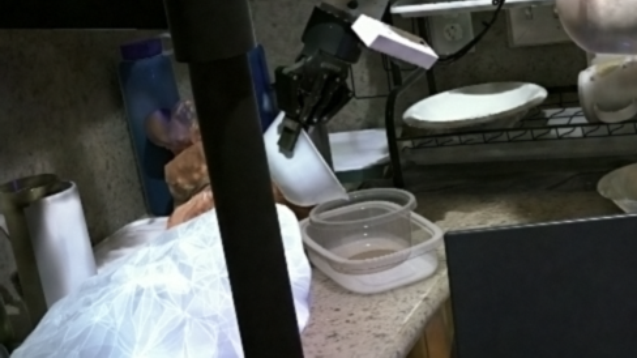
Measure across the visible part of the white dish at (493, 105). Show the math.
Real size ≈ 22.1 cm
Edge pixels: (404, 113), (542, 101)
Apparent size = √((542 - 404)² + (113 - 101)²) = 139 px
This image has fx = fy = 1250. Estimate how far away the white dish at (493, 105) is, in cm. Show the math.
Distance = focal length · real size / apparent size = 1250 · 22.1 / 139 = 198.7 cm
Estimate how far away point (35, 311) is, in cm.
145.1
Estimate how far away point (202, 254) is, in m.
1.211
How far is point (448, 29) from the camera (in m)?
2.132
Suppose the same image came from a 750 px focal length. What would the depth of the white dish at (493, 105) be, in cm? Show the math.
Distance = focal length · real size / apparent size = 750 · 22.1 / 139 = 119.2 cm
